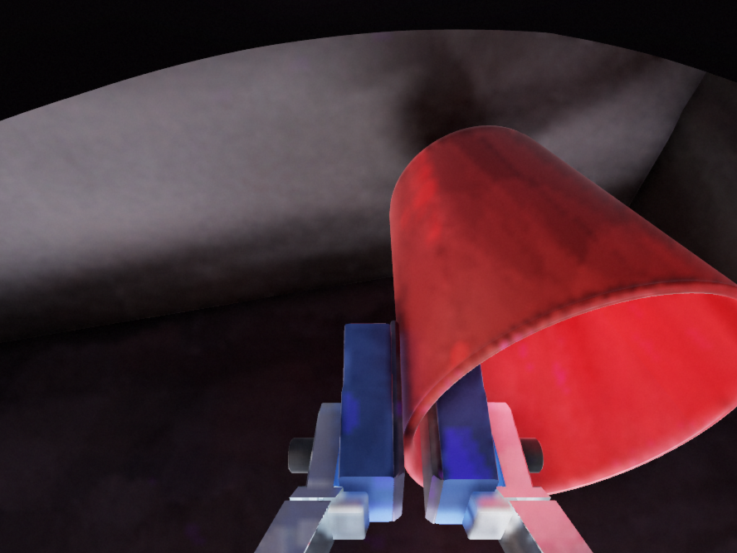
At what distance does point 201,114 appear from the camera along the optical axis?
0.160m

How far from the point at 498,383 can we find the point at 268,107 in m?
0.116

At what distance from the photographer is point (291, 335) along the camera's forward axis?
8.27 inches

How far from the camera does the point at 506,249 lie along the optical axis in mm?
89

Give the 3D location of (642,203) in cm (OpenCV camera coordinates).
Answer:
(12.4, -3.3, 21.2)

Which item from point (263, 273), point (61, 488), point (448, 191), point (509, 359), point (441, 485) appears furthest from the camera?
point (263, 273)

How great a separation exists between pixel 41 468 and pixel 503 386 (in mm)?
170

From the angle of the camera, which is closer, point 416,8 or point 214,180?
point 416,8

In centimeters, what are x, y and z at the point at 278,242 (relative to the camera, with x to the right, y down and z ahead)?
(-3.8, -1.5, 20.4)

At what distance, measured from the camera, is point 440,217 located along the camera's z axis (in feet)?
0.360

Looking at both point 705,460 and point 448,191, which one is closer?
point 448,191

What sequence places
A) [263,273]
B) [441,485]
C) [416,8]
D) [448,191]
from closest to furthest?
[416,8] < [441,485] < [448,191] < [263,273]

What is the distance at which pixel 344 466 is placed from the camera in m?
0.081

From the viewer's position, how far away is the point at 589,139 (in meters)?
0.189

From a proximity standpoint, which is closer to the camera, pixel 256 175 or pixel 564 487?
pixel 564 487

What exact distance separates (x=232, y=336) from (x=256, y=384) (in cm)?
2.9

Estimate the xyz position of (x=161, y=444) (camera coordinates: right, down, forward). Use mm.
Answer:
(-78, 63, 183)

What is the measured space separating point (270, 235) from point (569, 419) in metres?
0.132

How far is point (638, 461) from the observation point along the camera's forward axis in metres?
0.121

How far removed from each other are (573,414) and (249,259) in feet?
0.461

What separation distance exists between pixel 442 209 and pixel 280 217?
99mm

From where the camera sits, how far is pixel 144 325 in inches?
8.79

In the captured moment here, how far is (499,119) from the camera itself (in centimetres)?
17.7
